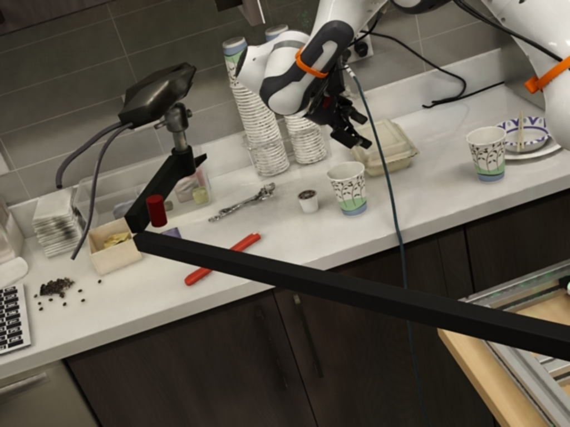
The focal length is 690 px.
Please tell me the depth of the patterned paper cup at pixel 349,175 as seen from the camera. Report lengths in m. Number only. 1.66
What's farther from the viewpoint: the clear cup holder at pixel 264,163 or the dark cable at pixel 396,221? clear cup holder
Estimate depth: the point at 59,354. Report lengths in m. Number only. 1.52
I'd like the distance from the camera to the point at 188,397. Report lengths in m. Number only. 1.66
